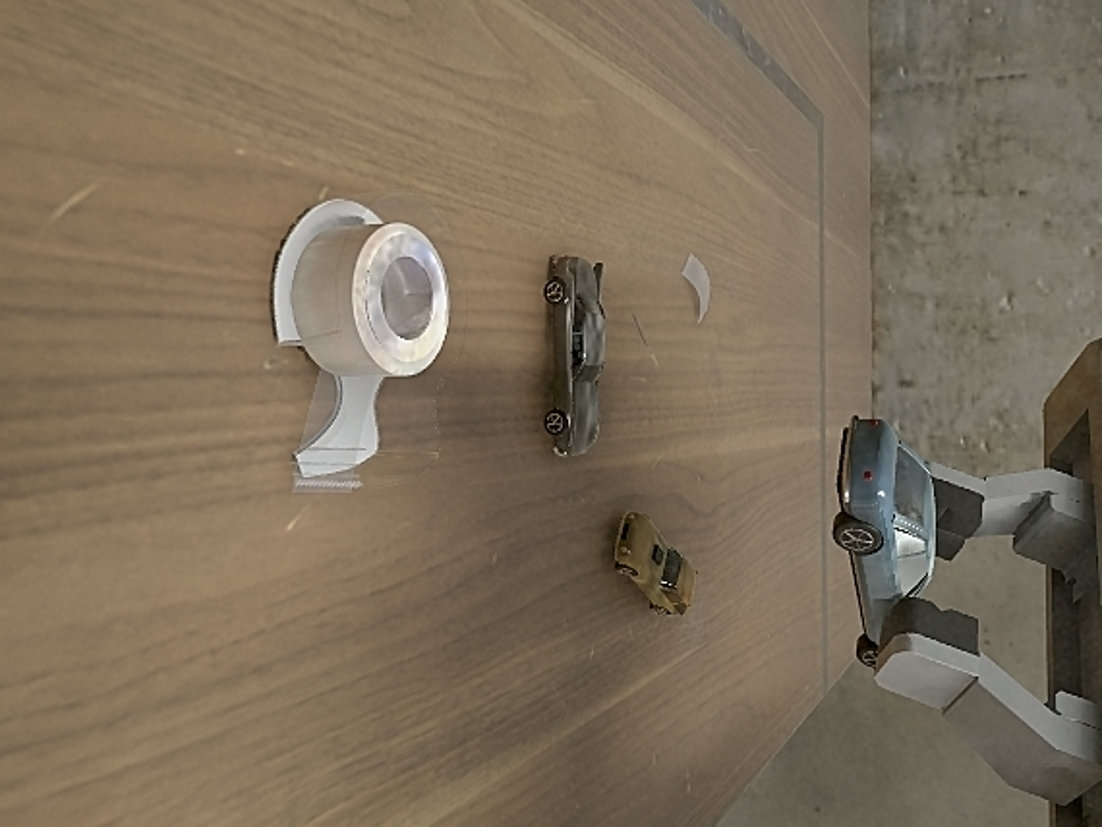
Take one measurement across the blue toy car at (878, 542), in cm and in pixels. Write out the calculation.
Actual span ~ 2.2 cm
Edges: (837, 542), (935, 542)
Apparent span = 935 - 837 = 98 px
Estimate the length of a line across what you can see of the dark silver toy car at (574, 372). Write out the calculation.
Actual span ~ 7.9 cm
Edges: (574, 256), (574, 456)
Apparent span = 456 - 256 = 200 px
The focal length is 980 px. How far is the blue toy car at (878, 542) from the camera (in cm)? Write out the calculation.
Distance from the camera = focal length * actual span / apparent span = 980 * 2.2 / 98 = 22.0 cm
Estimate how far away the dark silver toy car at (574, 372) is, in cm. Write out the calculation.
Distance from the camera = focal length * actual span / apparent span = 980 * 7.9 / 200 = 38.7 cm
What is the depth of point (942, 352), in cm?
101.8
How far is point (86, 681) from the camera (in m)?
0.205
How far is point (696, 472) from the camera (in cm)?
54.5
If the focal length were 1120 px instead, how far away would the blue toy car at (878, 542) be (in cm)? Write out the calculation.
Distance from the camera = focal length * actual span / apparent span = 1120 * 2.2 / 98 = 25.1 cm
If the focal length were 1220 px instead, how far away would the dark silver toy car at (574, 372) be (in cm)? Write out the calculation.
Distance from the camera = focal length * actual span / apparent span = 1220 * 7.9 / 200 = 48.2 cm
